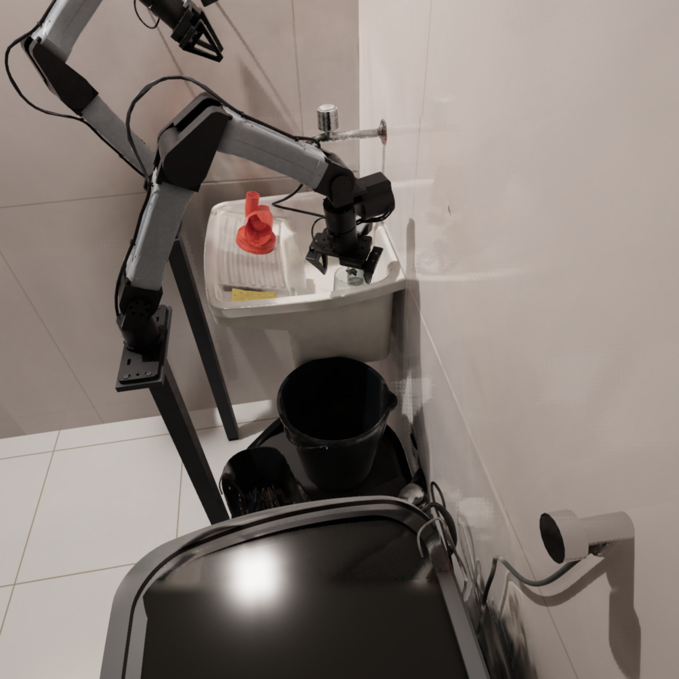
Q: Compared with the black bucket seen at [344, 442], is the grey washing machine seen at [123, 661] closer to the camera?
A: Yes
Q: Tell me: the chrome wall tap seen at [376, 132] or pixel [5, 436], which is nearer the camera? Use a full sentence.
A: In the depth comparison of the chrome wall tap seen at [376, 132] and pixel [5, 436], the closer one is the chrome wall tap seen at [376, 132].
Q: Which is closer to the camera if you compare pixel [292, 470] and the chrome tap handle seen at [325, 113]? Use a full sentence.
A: Comparing pixel [292, 470] with the chrome tap handle seen at [325, 113], the nearer to the camera is the chrome tap handle seen at [325, 113].
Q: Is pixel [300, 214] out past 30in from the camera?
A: Yes
